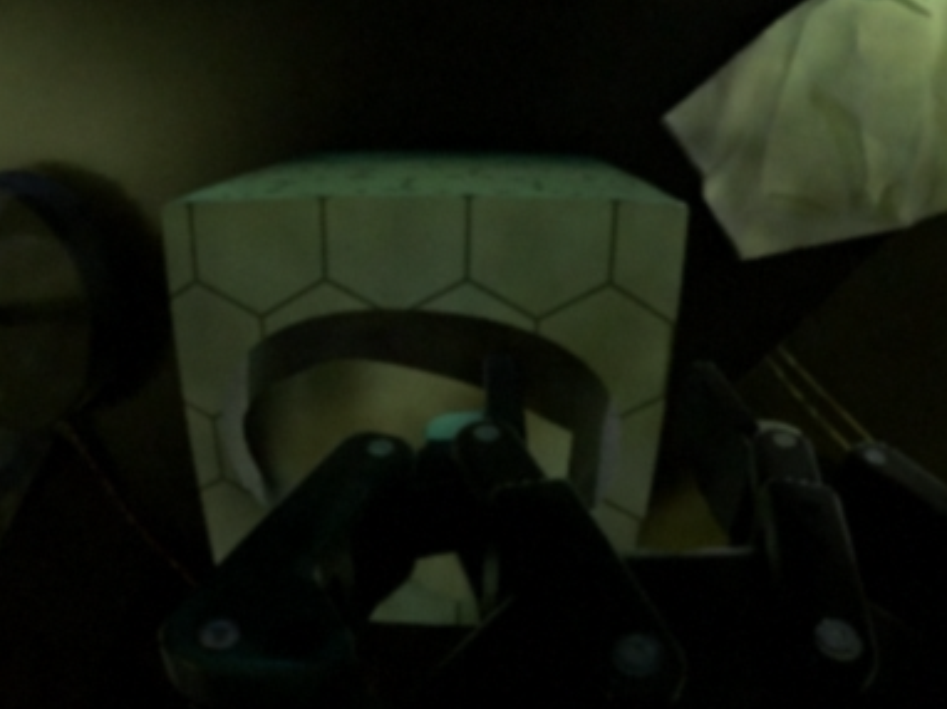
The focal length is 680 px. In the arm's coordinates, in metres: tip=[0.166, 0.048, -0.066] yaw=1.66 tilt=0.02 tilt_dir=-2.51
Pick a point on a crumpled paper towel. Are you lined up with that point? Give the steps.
Crumpled paper towel: at (792, 172)
Where the gripper would land: (594, 384)
Gap right in the image ≈ 0.091 m
Gap up in the image ≈ 0.051 m
Image right, in the arm's axes = (cos(yaw), sin(yaw)) = (cos(1.66), sin(1.66)) = (-0.089, 0.996)
Image up, in the arm's axes = (-sin(yaw), cos(yaw)) = (-0.996, -0.089)
Move = gap right × image right + gap up × image up = 0.091 × (-0.089, 0.996) + 0.051 × (-0.996, -0.089) = (-0.059, 0.086) m
Target = tip + move = (0.166, 0.048) + (-0.059, 0.086) = (0.107, 0.134) m
Length of the move = √((-0.059)² + 0.086²) = 0.104 m
Lined up (within 0.02 m)? 0.104 ≥ 0.02, so no
